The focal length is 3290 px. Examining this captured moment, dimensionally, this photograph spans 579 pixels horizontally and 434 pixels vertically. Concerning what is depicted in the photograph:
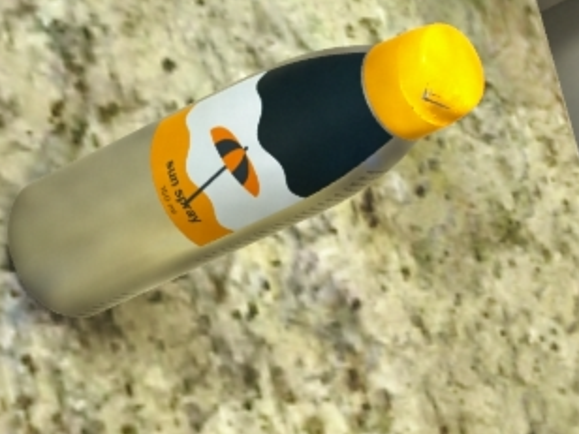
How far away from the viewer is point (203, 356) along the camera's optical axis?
4.013ft

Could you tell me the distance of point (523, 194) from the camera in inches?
55.23

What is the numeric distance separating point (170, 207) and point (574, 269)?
1.121 feet

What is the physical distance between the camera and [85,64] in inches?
48.30

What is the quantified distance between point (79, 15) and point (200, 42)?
6.4cm

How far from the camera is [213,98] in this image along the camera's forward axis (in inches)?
43.66

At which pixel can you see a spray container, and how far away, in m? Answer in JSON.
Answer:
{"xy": [312, 139], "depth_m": 1.074}

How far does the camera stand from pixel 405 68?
3.461 feet

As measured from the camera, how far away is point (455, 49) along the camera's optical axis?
1064 millimetres

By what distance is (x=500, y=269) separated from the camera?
1374mm

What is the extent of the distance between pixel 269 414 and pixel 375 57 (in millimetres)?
217

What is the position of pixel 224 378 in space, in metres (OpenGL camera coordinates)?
(-0.024, -0.060, -1.228)

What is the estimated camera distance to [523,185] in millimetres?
1405

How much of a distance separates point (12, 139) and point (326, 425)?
174 millimetres

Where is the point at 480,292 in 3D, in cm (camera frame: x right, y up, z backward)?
(7.9, -3.1, -135.9)
